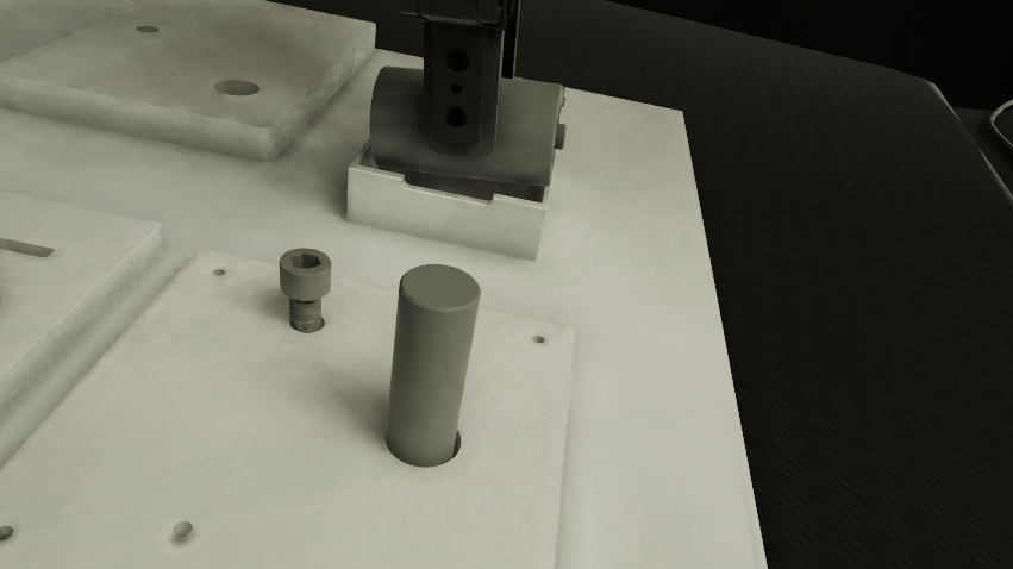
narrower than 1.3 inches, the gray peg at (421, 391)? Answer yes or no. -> Yes.
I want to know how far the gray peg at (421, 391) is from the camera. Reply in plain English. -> 5.8 inches.
